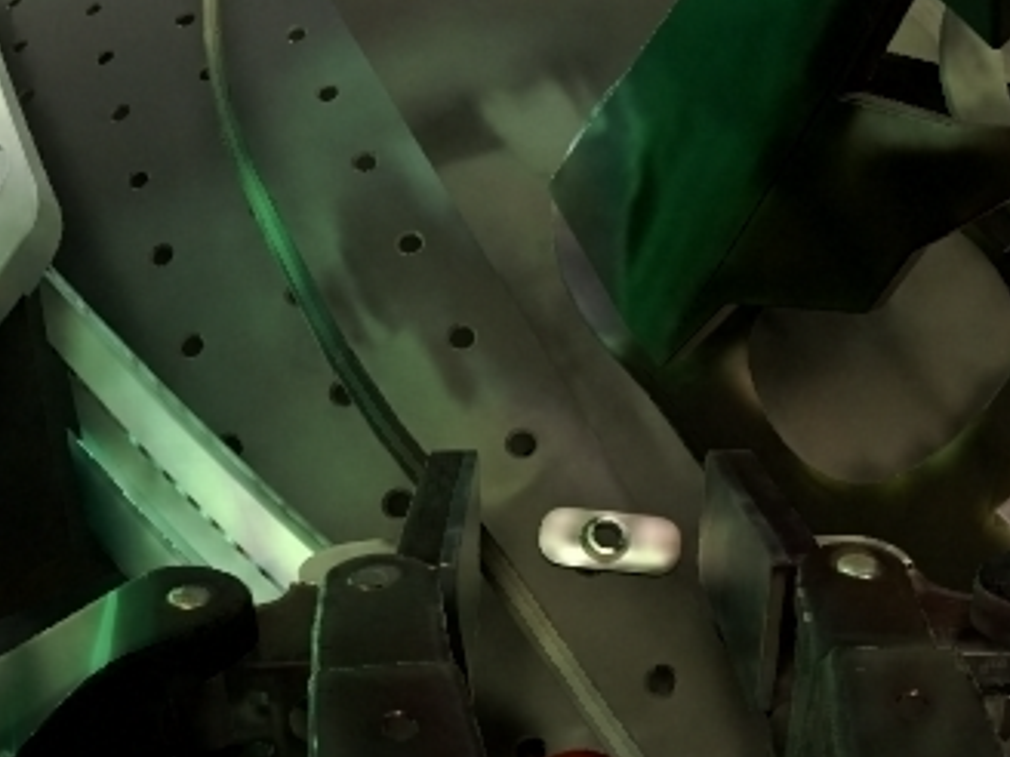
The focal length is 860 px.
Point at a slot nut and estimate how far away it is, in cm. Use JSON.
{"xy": [561, 540], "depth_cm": 14.7}
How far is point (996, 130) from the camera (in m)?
0.104
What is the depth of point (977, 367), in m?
0.176
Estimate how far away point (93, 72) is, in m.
0.208
